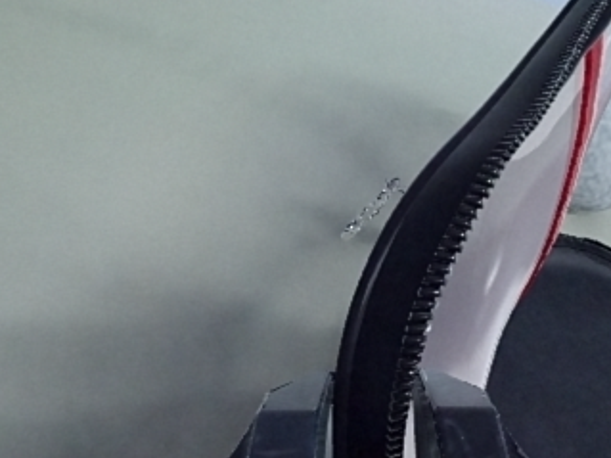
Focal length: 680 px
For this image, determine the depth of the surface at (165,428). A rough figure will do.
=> 18 cm.
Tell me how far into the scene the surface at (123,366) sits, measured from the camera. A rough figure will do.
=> 19 cm.
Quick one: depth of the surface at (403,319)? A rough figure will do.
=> 8 cm.
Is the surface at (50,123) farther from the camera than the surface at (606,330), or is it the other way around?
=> The surface at (606,330).
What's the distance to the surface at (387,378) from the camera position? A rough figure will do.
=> 8 cm.
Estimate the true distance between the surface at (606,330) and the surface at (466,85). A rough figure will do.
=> 25 cm.
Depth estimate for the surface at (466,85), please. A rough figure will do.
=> 50 cm.
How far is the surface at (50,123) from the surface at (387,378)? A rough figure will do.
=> 22 cm.
